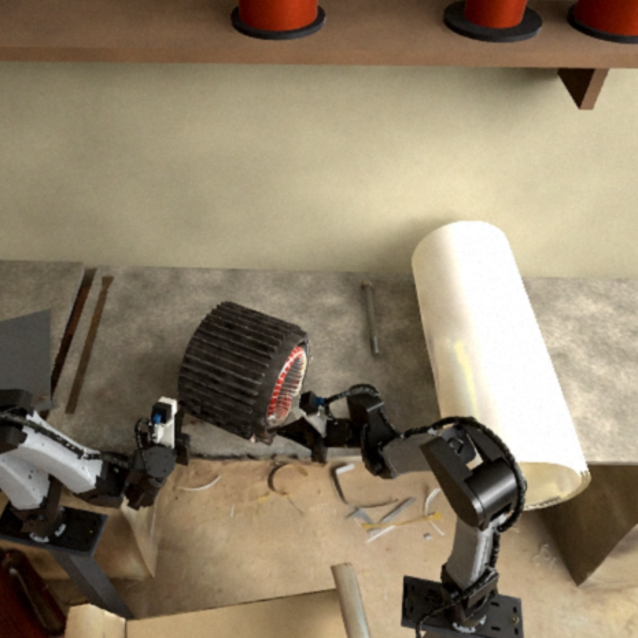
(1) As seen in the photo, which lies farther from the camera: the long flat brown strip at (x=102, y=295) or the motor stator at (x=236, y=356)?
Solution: long flat brown strip
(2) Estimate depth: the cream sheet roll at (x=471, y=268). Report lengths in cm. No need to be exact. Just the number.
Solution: 132
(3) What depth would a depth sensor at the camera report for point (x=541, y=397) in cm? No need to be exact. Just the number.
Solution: 111
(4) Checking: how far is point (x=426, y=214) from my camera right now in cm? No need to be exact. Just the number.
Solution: 150
